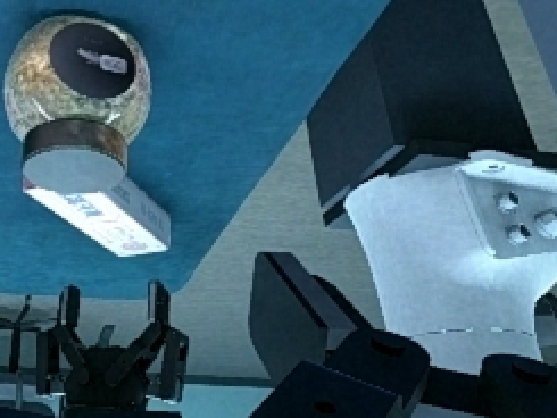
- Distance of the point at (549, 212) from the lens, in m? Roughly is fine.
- 0.64 m.
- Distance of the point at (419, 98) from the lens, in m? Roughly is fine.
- 0.65 m.
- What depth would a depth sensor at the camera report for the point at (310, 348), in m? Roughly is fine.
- 0.12 m.
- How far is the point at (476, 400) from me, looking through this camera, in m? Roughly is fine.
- 0.11 m.
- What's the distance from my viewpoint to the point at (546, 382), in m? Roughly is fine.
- 0.11 m.
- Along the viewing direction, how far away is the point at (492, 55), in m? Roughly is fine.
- 0.71 m.
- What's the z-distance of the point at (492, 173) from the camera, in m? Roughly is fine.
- 0.64 m.
